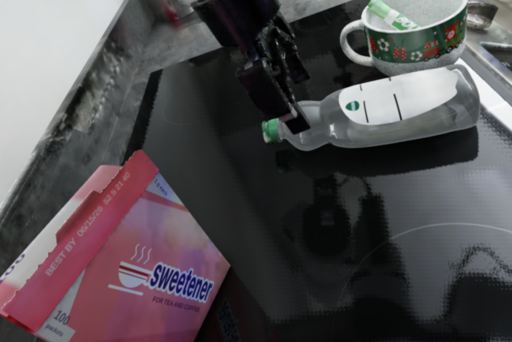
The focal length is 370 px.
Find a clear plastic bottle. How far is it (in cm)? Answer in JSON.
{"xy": [392, 121], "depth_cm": 38.9}
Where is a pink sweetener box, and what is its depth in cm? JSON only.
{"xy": [126, 293], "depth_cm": 26.3}
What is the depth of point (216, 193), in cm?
45.8
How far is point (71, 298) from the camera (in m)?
0.23
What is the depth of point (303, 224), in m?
0.38
